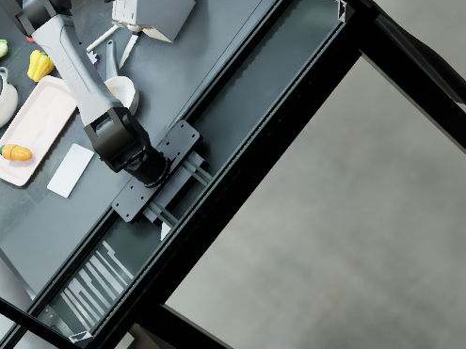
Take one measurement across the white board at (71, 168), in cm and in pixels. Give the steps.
Actual size: about 9.9 cm
Opposite edges: (57, 192), (84, 147)
Apparent size = sqrt((84 - 57)^2 + (192 - 147)^2) = 52 px
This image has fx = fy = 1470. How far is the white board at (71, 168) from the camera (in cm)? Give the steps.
Distance = focal length * actual size / apparent size = 1470 * 9.9 / 52 = 279.9 cm
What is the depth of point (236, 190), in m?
2.490
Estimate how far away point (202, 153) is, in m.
2.559
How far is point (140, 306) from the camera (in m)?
2.494
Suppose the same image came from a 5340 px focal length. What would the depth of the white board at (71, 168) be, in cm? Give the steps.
Distance = focal length * actual size / apparent size = 5340 * 9.9 / 52 = 1016.7 cm
